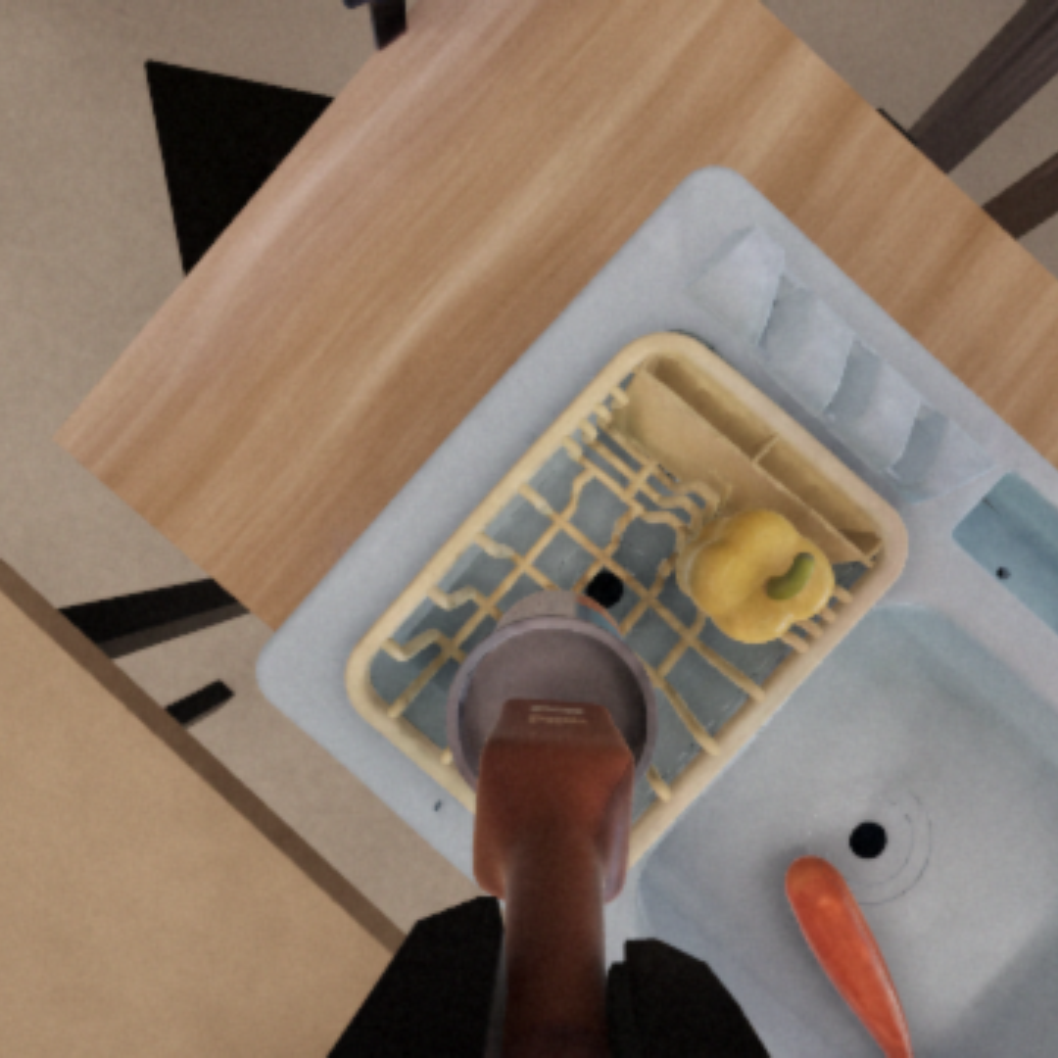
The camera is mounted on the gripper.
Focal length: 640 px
Q1. How far does the yellow bell pepper at (733,583) lie from the point of view of this shot?
a: 55 millimeters b: 215 millimeters c: 86 millimeters d: 136 millimeters
A1. b

Q2. Camera-to-yellow dish rack at (706,407) range?
a: 253 millimeters b: 446 millimeters c: 144 millimeters
A2. a

Q3. Please work out how wide the yellow bell pepper at (733,583) is.
a: 51 millimeters b: 31 millimeters
A3. a

Q4. Could you estimate how far the brown bottle at (556,944) is from the camera?
a: 176 millimeters b: 25 millimeters c: 47 millimeters d: 91 millimeters
A4. d

